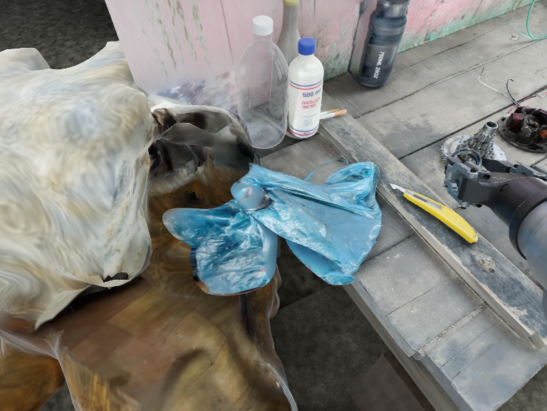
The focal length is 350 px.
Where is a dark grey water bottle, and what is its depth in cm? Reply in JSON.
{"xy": [379, 70], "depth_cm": 77.7}
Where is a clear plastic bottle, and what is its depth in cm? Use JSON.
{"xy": [273, 72], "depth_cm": 55.9}
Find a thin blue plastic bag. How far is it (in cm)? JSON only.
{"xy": [337, 211], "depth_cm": 56.9}
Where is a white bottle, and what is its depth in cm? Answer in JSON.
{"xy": [308, 106], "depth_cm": 64.2}
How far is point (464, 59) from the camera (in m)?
0.89
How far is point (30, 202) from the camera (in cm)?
48.0
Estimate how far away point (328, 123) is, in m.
0.72
